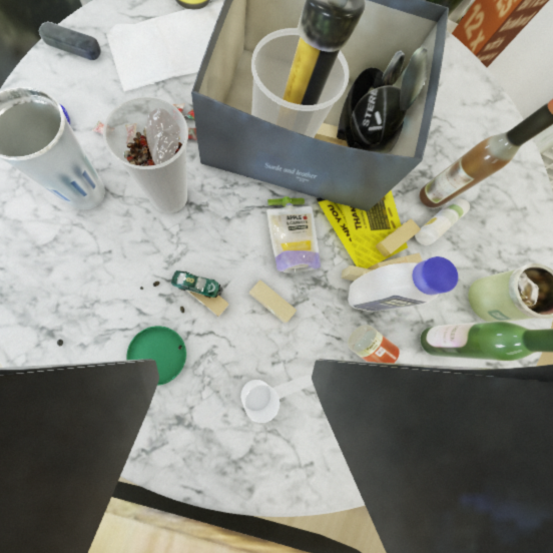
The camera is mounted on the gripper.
true distance the green sauce bottle @ x=478, y=346 to the dark green toy car @ x=179, y=278: 39.7 cm
point x=348, y=6 to the tumbler @ x=44, y=129 dist: 37.5 cm
estimated depth of the tumbler @ x=44, y=129: 27.7 cm
